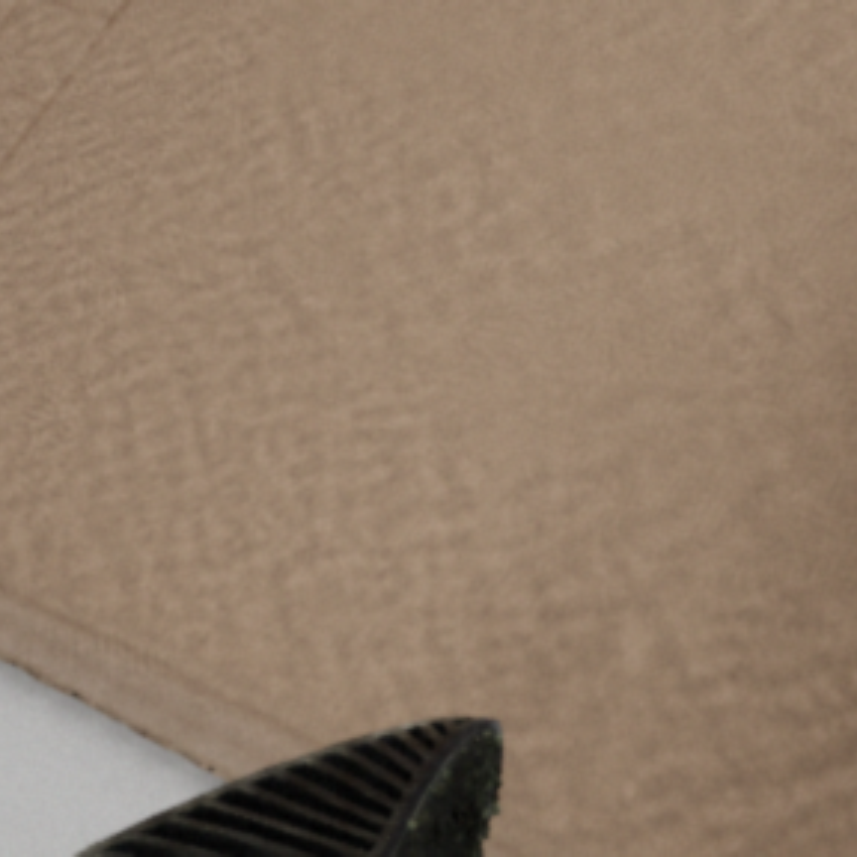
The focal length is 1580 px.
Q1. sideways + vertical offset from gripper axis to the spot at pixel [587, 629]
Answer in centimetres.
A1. left by 1.9 centimetres / down by 3.1 centimetres

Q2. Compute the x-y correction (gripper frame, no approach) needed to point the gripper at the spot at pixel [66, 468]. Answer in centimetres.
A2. left by 13.8 centimetres / down by 2.1 centimetres

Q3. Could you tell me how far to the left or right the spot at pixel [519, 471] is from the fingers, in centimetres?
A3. left by 3.4 centimetres

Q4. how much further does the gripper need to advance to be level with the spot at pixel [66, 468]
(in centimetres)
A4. 17.3 centimetres

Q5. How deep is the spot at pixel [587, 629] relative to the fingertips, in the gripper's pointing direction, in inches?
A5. 4.2 inches

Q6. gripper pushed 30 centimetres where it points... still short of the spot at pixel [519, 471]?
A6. no

